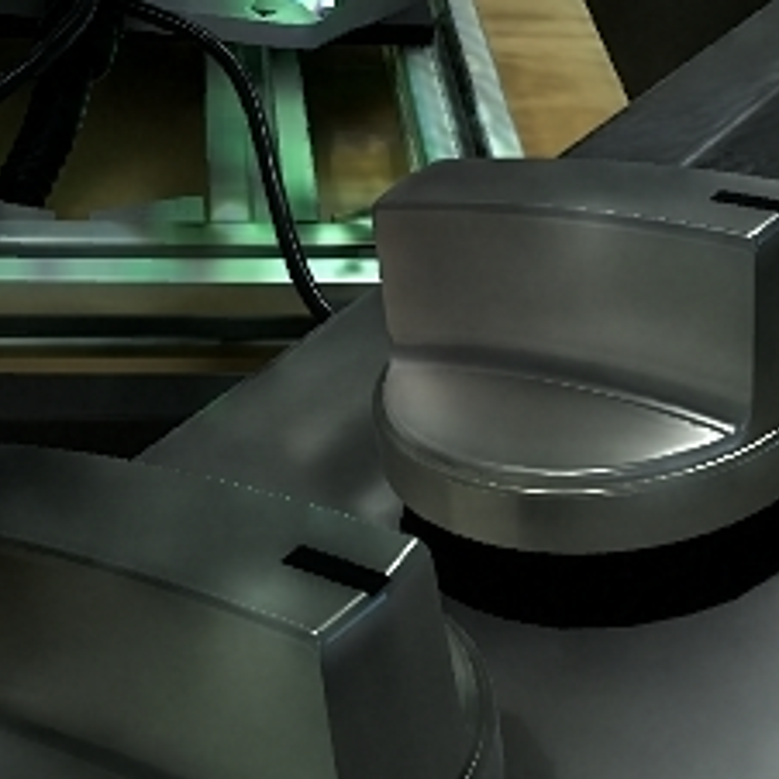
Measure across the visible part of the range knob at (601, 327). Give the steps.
True span: about 4.4 cm
Edges: (601, 158), (601, 550)
Apparent span = 550 - 158 = 392 px
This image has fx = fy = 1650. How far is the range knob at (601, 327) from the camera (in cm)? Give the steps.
Depth = focal length * true span / apparent span = 1650 * 4.4 / 392 = 18.5 cm
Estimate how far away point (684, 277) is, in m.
0.17
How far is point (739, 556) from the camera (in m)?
0.19
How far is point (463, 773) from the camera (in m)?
0.14
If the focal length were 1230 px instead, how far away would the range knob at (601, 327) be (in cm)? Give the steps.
Depth = focal length * true span / apparent span = 1230 * 4.4 / 392 = 13.8 cm
